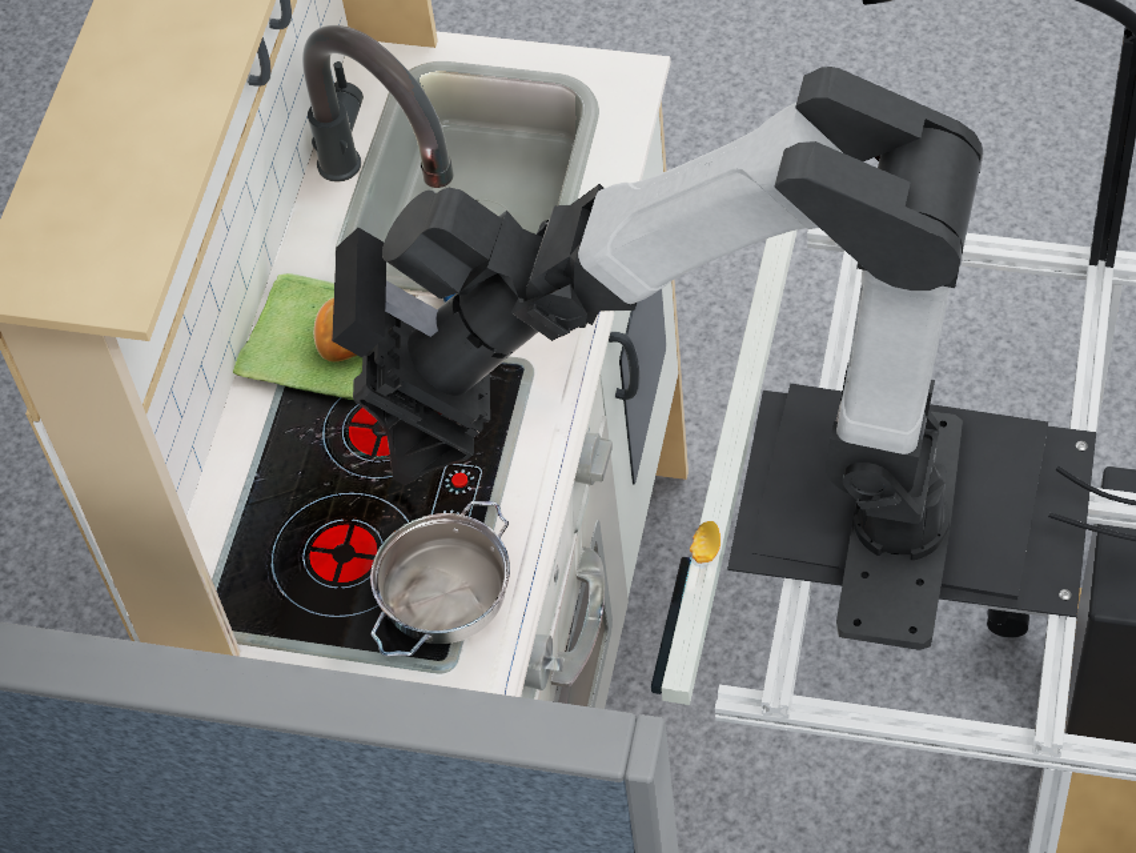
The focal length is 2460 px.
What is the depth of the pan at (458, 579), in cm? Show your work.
Physical span ≈ 10.1 cm
Edge pixels: (370, 581), (509, 576)
Span in pixels = sqrt((509 - 370)^2 + (581 - 576)^2) = 139 px
Distance from the camera = focal length * physical span / span in pixels = 2460 * 10.1 / 139 = 178.7 cm
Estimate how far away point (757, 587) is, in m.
2.545
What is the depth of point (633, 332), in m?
2.129
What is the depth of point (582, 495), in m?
1.995
